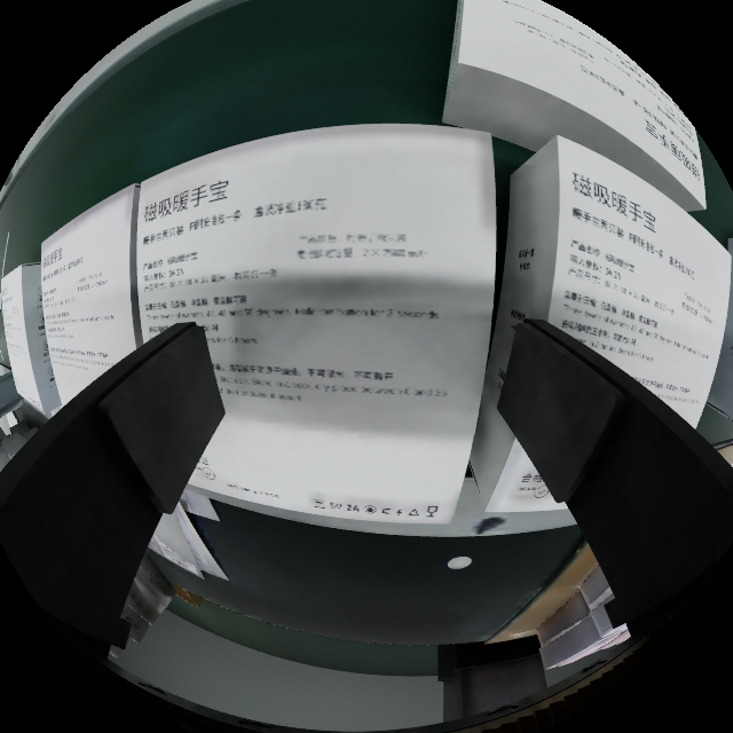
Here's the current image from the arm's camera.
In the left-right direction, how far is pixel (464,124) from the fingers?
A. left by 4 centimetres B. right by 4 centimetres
B
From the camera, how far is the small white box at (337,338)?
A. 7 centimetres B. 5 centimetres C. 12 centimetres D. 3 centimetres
A
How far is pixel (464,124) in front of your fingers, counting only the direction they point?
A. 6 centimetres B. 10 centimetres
A
